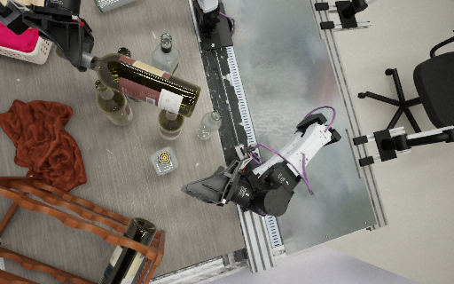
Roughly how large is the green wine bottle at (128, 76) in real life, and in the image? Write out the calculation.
Physical size ≈ 24.5 cm
Endpoints: (81, 57), (196, 103)
Size in the image = √((196 - 81)² + (103 - 57)²) = 124 px
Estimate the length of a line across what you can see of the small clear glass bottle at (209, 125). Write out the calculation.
Physical size ≈ 5.9 cm
Endpoints: (200, 120), (218, 130)
Size in the image = √((218 - 200)² + (130 - 120)²) = 21 px
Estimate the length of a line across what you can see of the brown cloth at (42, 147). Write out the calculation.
Physical size ≈ 25.8 cm
Endpoints: (33, 101), (50, 184)
Size in the image = √((50 - 33)² + (184 - 101)²) = 85 px
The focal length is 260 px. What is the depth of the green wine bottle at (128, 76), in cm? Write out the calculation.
Depth = focal length · physical size / size in the image = 260 · 24.5 / 124 = 51.4 cm
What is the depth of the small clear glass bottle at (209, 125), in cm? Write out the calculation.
Depth = focal length · physical size / size in the image = 260 · 5.9 / 21 = 73.0 cm
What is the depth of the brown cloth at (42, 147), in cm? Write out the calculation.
Depth = focal length · physical size / size in the image = 260 · 25.8 / 85 = 78.9 cm
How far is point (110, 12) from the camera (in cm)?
91.3
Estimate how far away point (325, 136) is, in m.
0.703
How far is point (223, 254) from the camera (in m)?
0.880
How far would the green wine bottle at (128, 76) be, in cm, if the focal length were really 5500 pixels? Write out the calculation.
Depth = focal length · physical size / size in the image = 5500 · 24.5 / 124 = 1086.7 cm
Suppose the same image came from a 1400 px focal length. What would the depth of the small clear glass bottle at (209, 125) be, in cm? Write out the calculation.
Depth = focal length · physical size / size in the image = 1400 · 5.9 / 21 = 393.3 cm
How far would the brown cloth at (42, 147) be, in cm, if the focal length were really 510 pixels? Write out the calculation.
Depth = focal length · physical size / size in the image = 510 · 25.8 / 85 = 154.8 cm
